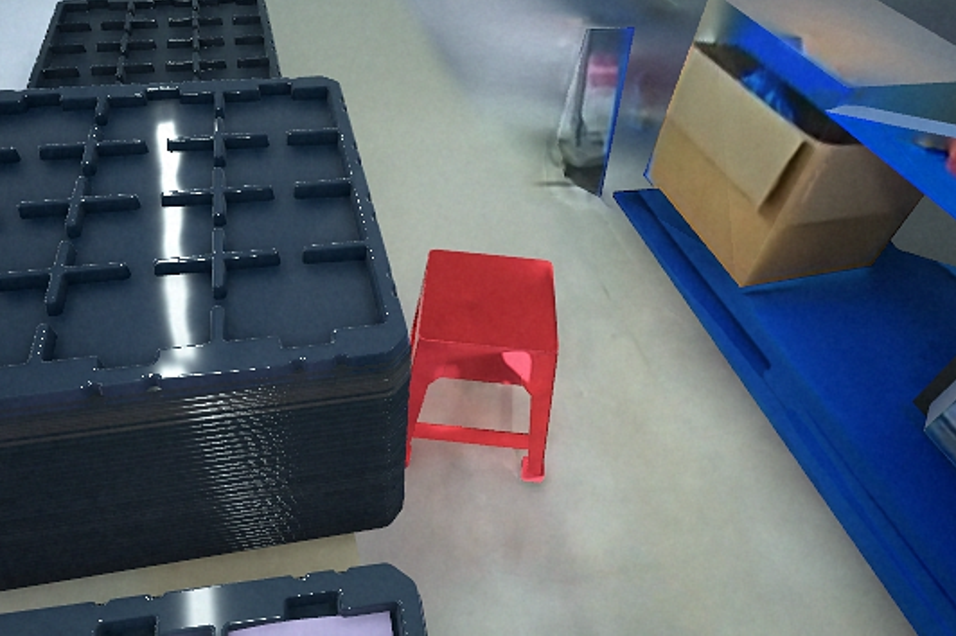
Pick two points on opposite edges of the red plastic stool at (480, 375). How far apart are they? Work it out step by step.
True size ≈ 40.7 cm
Edge pixels: (474, 443), (493, 255)
Size in pixels = √((493 - 474)² + (443 - 255)²) = 189 px
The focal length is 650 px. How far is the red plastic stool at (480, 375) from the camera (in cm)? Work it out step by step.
Distance from the camera = focal length · true size / size in pixels = 650 · 40.7 / 189 = 140.0 cm
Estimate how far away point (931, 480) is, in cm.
142.9
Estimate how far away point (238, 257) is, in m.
0.462
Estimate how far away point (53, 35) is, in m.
1.010
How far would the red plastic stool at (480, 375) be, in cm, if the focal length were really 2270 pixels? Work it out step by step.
Distance from the camera = focal length · true size / size in pixels = 2270 · 40.7 / 189 = 488.8 cm
